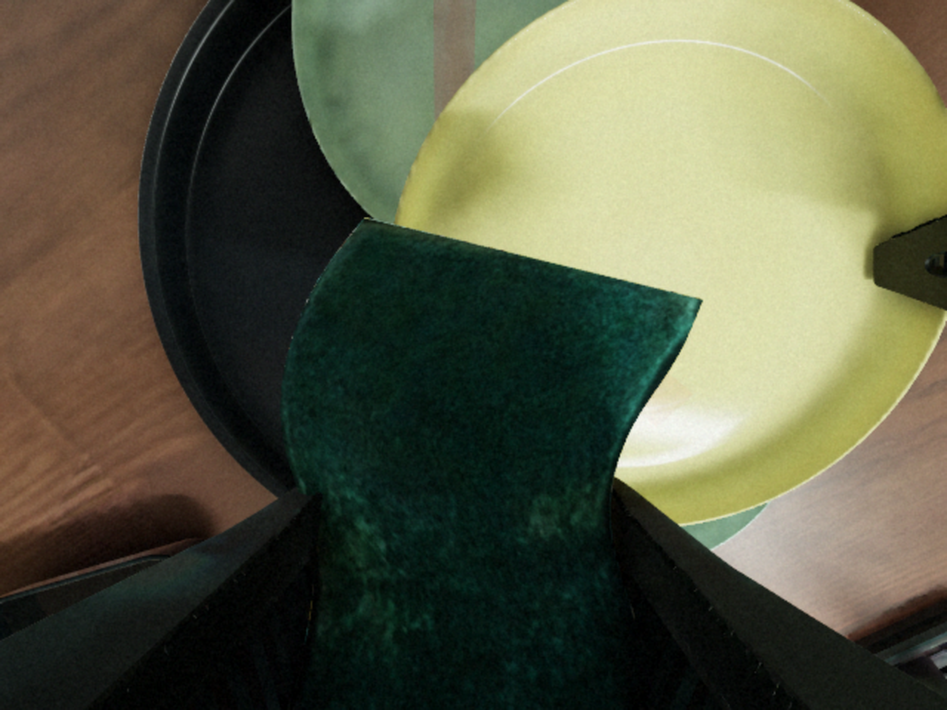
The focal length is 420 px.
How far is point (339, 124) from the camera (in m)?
0.219
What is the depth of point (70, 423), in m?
0.282
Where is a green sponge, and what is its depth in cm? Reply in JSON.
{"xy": [435, 511], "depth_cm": 7.1}
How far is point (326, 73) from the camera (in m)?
0.210
